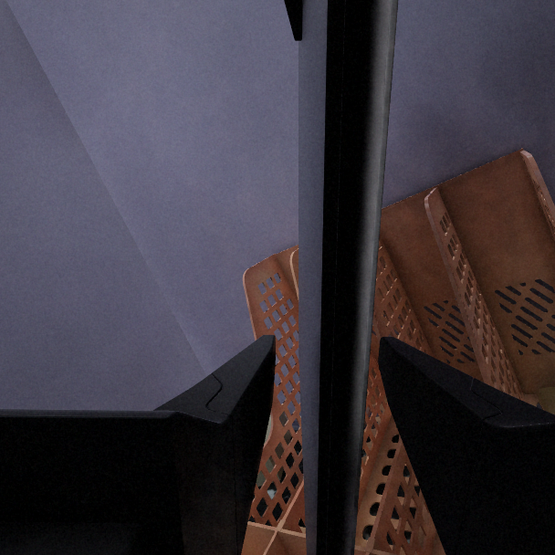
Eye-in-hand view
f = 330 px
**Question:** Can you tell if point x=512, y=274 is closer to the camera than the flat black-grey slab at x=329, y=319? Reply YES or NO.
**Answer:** NO.

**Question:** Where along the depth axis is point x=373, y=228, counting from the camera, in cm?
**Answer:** 6.0 cm.

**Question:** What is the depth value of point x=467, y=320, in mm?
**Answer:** 267 mm.

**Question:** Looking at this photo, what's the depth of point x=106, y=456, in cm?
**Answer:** 3.9 cm.

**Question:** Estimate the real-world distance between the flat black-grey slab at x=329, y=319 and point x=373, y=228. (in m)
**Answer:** 0.022 m.

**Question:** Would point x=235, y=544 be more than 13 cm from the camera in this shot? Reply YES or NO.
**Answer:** NO.

